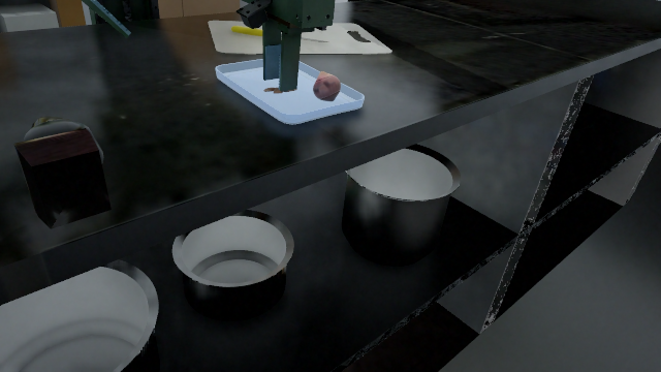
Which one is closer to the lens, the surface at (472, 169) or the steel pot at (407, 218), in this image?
The steel pot at (407, 218)
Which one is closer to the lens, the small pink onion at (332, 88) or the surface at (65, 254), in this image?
The surface at (65, 254)
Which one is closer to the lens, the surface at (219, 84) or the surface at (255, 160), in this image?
The surface at (255, 160)
